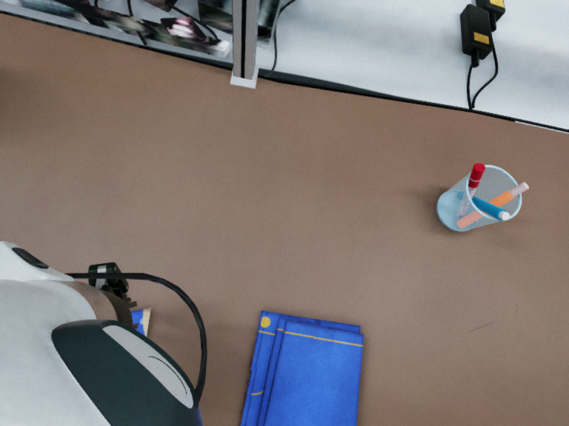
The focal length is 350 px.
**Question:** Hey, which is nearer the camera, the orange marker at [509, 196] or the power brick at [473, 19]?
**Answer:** Of the two, the orange marker at [509, 196] and the power brick at [473, 19], the one nearest the camera is the orange marker.

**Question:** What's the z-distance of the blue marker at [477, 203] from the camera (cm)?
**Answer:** Seen from the camera, the blue marker at [477, 203] lies at a depth of 57.0 centimetres.

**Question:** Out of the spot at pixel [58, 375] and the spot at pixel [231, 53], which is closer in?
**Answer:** Between the spot at pixel [58, 375] and the spot at pixel [231, 53], the lens is nearest to the spot at pixel [58, 375].

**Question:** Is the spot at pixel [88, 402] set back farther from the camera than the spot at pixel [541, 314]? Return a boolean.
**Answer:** False

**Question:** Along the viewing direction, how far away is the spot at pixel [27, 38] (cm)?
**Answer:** The spot at pixel [27, 38] lies at roughly 62.7 centimetres from the camera.

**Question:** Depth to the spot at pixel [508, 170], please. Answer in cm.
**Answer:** The camera is separated from the spot at pixel [508, 170] by 67.6 centimetres.

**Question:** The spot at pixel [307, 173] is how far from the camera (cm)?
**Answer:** Looking through the camera, the spot at pixel [307, 173] is about 61.9 centimetres away.

